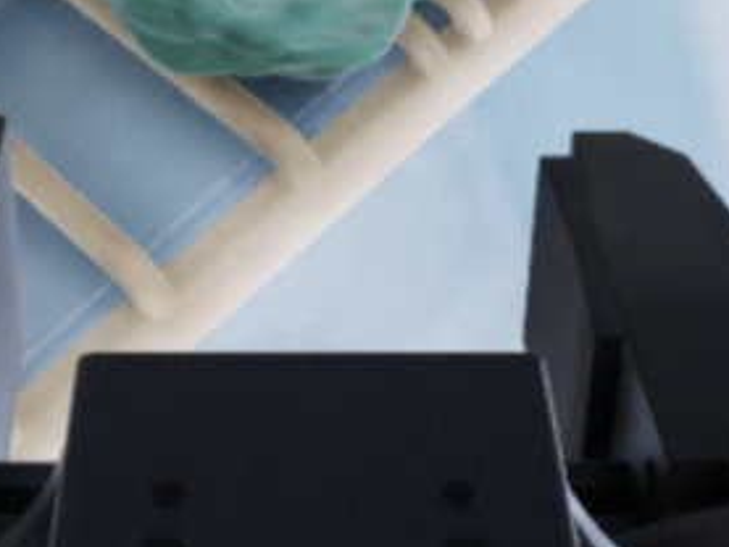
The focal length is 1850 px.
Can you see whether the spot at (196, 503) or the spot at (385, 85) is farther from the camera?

the spot at (385, 85)

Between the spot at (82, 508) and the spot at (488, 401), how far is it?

23 millimeters

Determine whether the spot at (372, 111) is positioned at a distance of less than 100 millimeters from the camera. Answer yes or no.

no

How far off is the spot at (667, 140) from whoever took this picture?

326 millimeters

